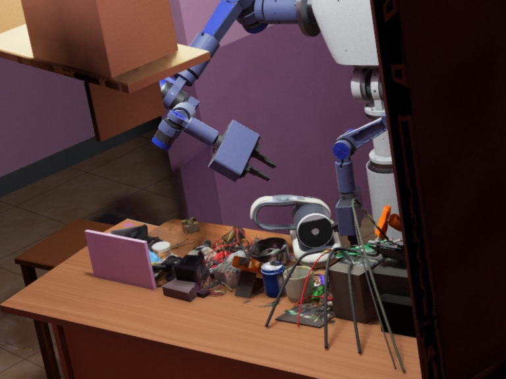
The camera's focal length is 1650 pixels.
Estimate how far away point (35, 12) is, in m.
3.632
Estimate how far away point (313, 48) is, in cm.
611.7
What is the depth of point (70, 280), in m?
4.827
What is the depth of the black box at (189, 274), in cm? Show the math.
True size ≈ 13.7 cm
Edges: (162, 286), (206, 267)
Size in the image = √((206 − 162)² + (286 − 267)²) = 48 px
Depth = focal length × true size / size in the image = 1650 × 13.7 / 48 = 470.9 cm
